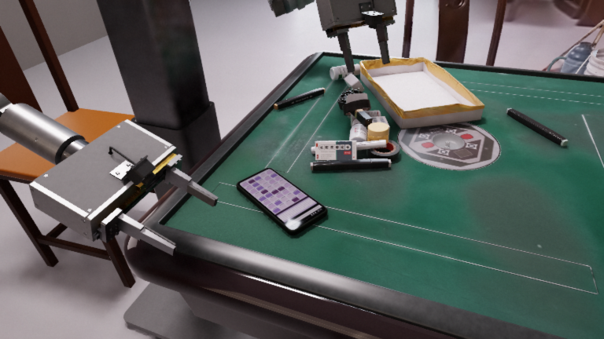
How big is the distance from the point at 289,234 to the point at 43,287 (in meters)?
1.341

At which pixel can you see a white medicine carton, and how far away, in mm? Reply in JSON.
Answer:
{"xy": [341, 146], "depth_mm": 705}

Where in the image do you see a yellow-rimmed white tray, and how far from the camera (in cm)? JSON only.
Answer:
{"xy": [410, 103], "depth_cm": 91.8}

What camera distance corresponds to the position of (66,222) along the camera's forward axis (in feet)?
1.443

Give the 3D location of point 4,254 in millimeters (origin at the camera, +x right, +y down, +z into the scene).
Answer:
(-1239, 355, 1597)

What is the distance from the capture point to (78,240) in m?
1.647

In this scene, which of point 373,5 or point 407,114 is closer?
point 373,5

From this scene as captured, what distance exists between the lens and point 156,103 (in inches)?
35.19

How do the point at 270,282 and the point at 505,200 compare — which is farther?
the point at 505,200

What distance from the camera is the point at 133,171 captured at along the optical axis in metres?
0.441

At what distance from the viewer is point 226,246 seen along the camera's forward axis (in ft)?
1.826

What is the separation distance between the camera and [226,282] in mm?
526

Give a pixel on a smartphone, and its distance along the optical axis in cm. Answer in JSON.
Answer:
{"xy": [299, 218], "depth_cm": 59.7}

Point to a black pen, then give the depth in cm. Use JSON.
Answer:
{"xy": [526, 121], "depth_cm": 81.0}

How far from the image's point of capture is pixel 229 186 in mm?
690

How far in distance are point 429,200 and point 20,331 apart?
1.440 meters

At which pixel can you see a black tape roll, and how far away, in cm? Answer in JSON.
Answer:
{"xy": [364, 103], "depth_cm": 79.6}

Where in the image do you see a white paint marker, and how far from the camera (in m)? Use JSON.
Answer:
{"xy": [367, 145], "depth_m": 0.731}

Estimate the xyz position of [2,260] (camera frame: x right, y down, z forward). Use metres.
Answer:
(-1.224, 0.375, 1.569)

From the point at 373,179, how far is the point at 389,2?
0.347 metres

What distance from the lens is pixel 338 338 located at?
47.5 cm

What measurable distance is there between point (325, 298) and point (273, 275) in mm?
77

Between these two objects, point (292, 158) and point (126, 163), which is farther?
point (292, 158)
